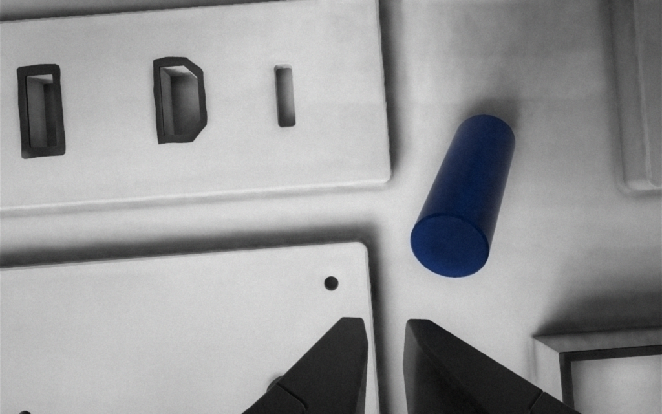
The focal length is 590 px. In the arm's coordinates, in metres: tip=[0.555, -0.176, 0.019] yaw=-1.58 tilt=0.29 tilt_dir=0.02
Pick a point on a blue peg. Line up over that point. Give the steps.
Blue peg: pixel (476, 192)
Where the gripper would land: (367, 308)
Gap right in the picture ≈ 0.020 m
Gap up in the picture ≈ 0.030 m
Picture right, in the arm's axes = (cos(yaw), sin(yaw)) = (cos(-1.58), sin(-1.58)) = (-0.009, -1.000)
Picture up, in the arm's axes = (-sin(yaw), cos(yaw)) = (1.000, -0.009)
Move = gap right × picture right + gap up × picture up = 0.020 × (-0.009, -1.000) + 0.030 × (1.000, -0.009) = (0.030, -0.020) m
Goal = tip + move = (0.555, -0.176) + (0.030, -0.020) = (0.585, -0.196) m
Length of the move = √(0.030² + (-0.020)²) = 0.036 m
Lined up before moving (within 0.02 m)? 0.036 ≥ 0.02, so no
